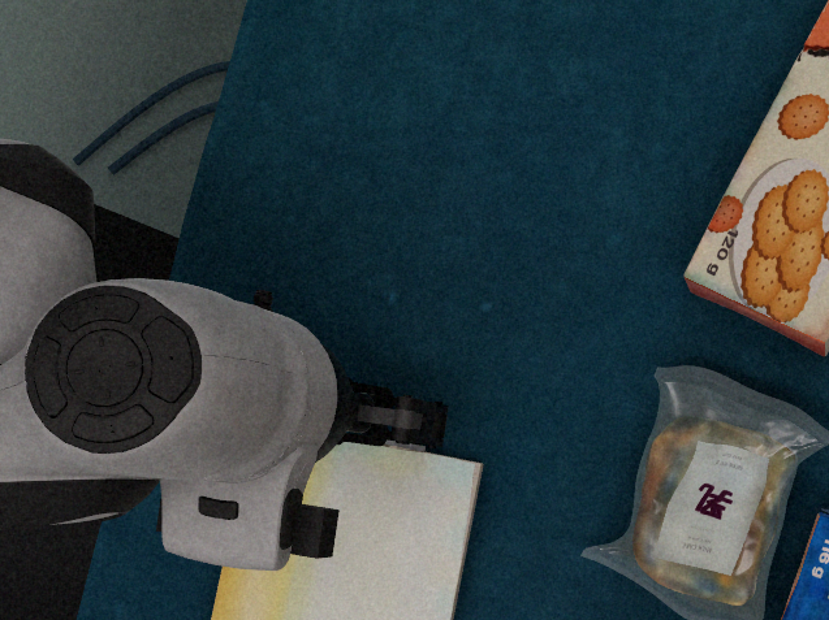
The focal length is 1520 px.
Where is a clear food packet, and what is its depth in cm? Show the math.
Pixel: (715, 428)
Opposite edges: (667, 605), (754, 390)
Apparent size = √((754 − 667)² + (605 − 390)²) = 232 px
True size ≈ 13.2 cm
Distance = focal length × true size ÷ apparent size = 1520 × 13.2 ÷ 232 = 86.5 cm
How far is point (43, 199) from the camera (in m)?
0.685
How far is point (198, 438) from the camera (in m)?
0.632
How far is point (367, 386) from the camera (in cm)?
86.0
